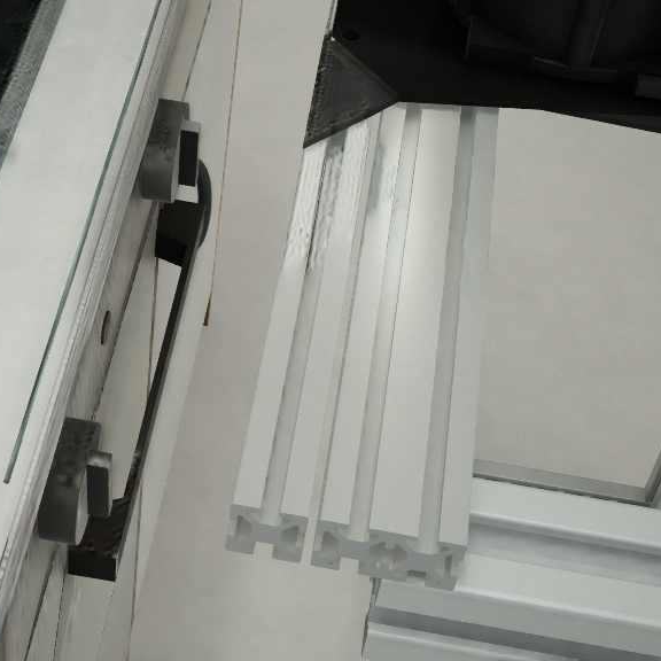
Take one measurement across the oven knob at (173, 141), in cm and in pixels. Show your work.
Actual size ≈ 4.1 cm
Edge pixels: (165, 201), (179, 101)
Size in the image = √((179 − 165)² + (201 − 101)²) = 101 px
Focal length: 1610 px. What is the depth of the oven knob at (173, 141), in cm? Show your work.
Depth = focal length × actual size ÷ size in the image = 1610 × 4.1 ÷ 101 = 65.4 cm
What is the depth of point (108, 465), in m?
0.529
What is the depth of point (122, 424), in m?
0.745
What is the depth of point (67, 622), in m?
0.662
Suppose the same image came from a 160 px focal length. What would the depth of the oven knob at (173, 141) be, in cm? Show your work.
Depth = focal length × actual size ÷ size in the image = 160 × 4.1 ÷ 101 = 6.5 cm
